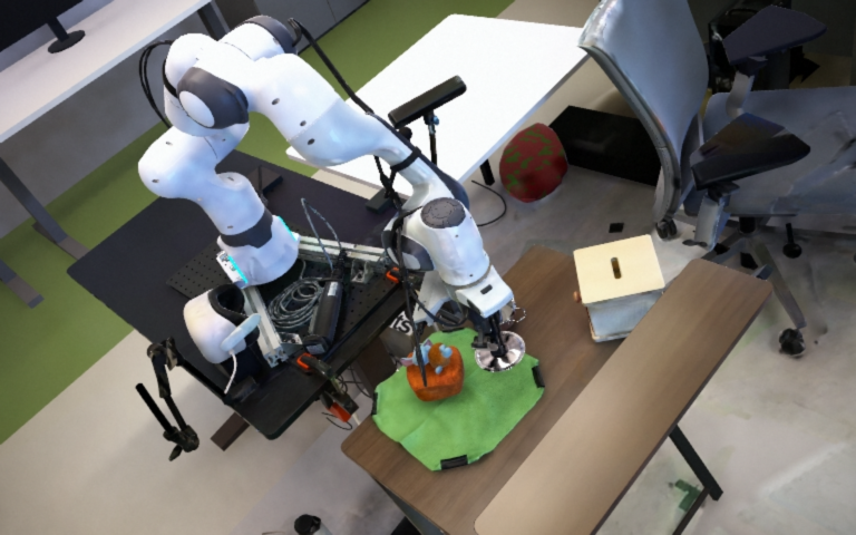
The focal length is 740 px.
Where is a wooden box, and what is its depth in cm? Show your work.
Position in the image: (606, 290)
Edge pixels: (574, 299), (663, 279)
Apparent size = sqrt((663 - 574)**2 + (299 - 279)**2) = 91 px
True size ~ 17.8 cm
Depth = focal length * true size / apparent size = 740 * 17.8 / 91 = 144.7 cm
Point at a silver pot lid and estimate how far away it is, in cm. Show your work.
Position in the image: (485, 361)
Edge pixels: (482, 367), (521, 338)
Apparent size = sqrt((521 - 482)**2 + (367 - 338)**2) = 49 px
True size ~ 9.4 cm
Depth = focal length * true size / apparent size = 740 * 9.4 / 49 = 142.0 cm
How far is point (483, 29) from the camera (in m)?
2.44
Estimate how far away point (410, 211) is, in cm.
122.5
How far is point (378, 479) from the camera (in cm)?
135.4
